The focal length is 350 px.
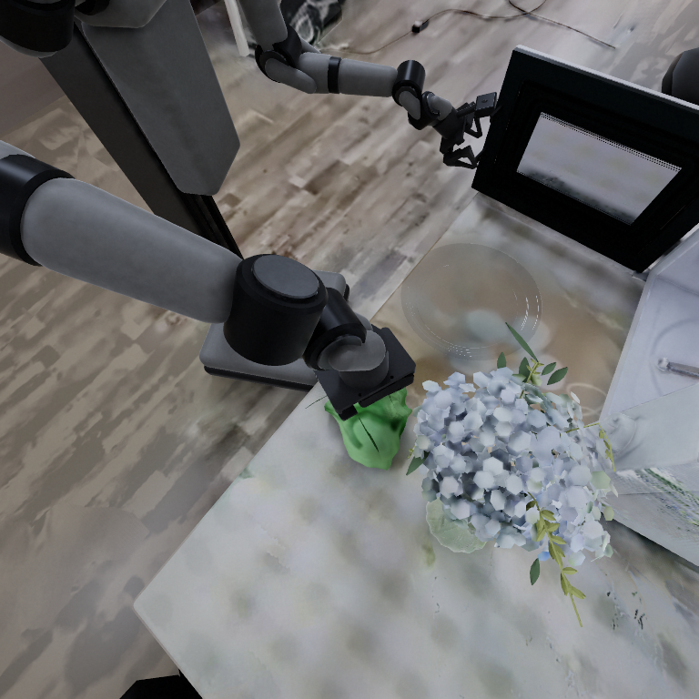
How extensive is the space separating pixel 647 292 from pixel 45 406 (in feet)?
6.426

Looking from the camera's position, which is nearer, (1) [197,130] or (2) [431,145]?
(1) [197,130]

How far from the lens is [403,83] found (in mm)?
716

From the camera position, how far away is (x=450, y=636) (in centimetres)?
43.7

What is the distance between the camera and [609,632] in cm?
43.1

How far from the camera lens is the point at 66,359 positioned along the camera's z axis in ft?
4.925

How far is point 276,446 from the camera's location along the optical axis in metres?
0.546

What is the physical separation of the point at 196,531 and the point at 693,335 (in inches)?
31.96

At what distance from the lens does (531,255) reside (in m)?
0.668

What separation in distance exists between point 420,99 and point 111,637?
1726 millimetres

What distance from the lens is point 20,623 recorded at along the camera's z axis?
111.6cm

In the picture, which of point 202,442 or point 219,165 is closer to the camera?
point 219,165

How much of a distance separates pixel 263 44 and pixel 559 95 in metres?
0.565

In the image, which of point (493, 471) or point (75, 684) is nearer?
point (493, 471)

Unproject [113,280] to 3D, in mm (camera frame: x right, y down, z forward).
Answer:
(-147, -43, 216)

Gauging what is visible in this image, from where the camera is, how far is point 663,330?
54.7 centimetres

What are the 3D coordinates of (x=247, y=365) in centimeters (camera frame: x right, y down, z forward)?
(-36.5, 5.7, 123.9)
